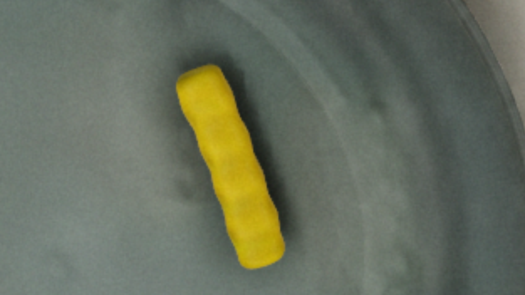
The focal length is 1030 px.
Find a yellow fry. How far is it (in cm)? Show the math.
Location: (235, 180)
Opposite edges: (195, 68), (268, 264)
Size in pixels = √((268 − 195)² + (264 − 68)²) = 209 px
True size ≈ 5.3 cm
Distance = focal length × true size ÷ size in pixels = 1030 × 5.3 ÷ 209 = 26.1 cm
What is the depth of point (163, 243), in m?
0.280
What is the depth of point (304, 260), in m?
0.282
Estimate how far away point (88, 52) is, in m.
0.258
